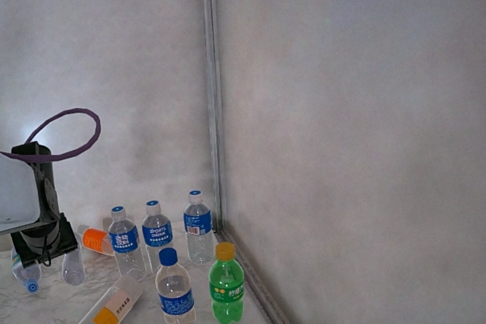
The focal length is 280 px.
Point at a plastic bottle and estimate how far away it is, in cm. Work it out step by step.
Pixel: (183, 315)
Edge pixels: (159, 299), (191, 292)
Size in pixels = √((191 − 159)² + (299 − 292)²) = 33 px
True size ≈ 5.4 cm
Distance from the camera = focal length × true size / size in pixels = 280 × 5.4 / 33 = 45.8 cm
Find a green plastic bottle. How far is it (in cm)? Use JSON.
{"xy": [220, 281], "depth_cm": 42.2}
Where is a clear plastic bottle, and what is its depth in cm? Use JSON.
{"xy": [94, 320], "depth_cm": 41.6}
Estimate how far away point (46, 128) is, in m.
0.62
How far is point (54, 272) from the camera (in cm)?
61.8
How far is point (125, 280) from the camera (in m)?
0.51
